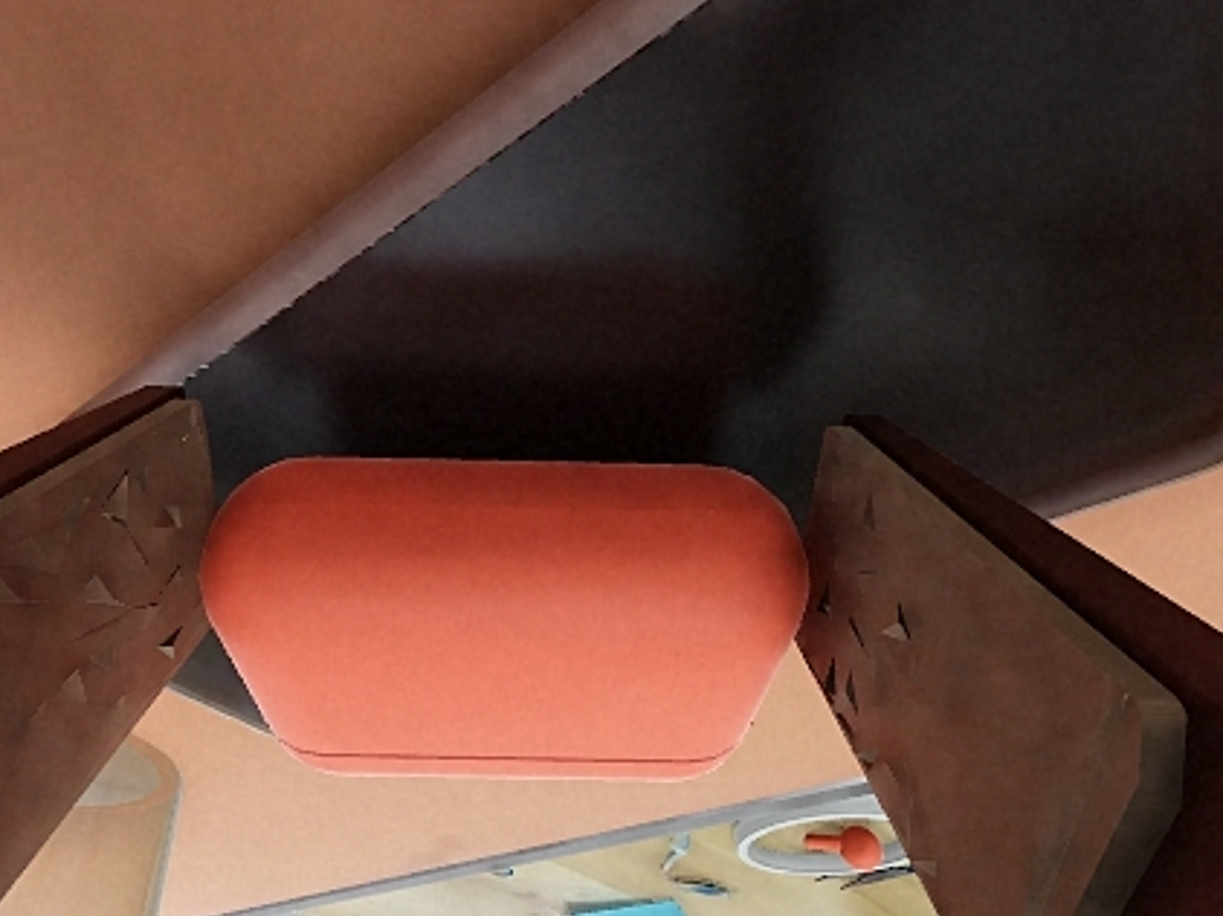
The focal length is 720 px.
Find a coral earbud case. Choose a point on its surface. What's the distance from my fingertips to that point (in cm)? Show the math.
Where the fingertips would meet: pixel (508, 520), depth ≈ 7.1 cm
Coral earbud case: pixel (352, 673), depth ≈ 6.4 cm
Ahead = object depth - fingertip depth = 6.4 - 7.1 = -0.7 cm
Right of the fingertips ≈ -1.4 cm
Down from the fingertips ≈ 1.3 cm
Distance = √(ahead² + right² + down²) = √((-0.7)² + (-1.4)² + 1.3²) = 2.0 cm
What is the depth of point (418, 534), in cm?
6.0
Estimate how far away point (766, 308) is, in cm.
7.0
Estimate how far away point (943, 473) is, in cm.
5.4
